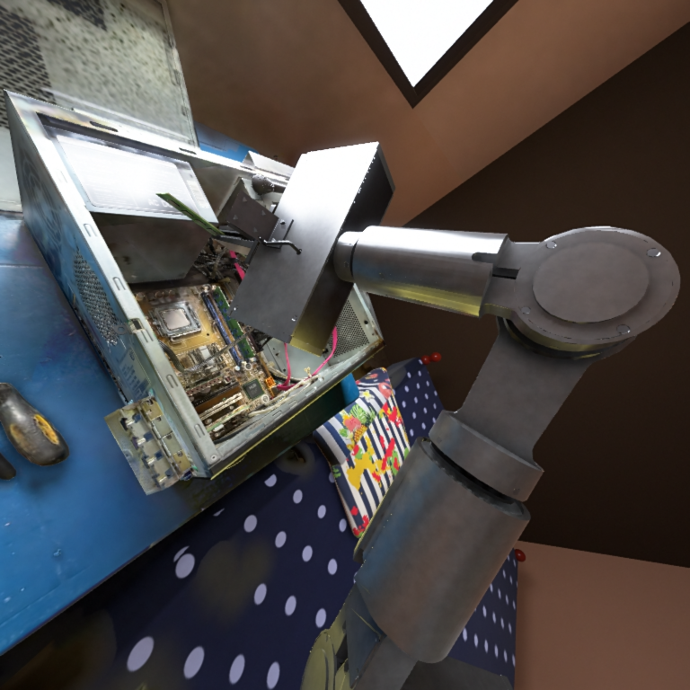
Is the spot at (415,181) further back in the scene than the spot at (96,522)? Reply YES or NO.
YES.
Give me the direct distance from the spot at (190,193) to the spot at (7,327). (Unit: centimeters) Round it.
25
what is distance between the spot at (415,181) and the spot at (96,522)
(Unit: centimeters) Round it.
156
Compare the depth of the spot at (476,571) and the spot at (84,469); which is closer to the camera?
spot at (476,571)
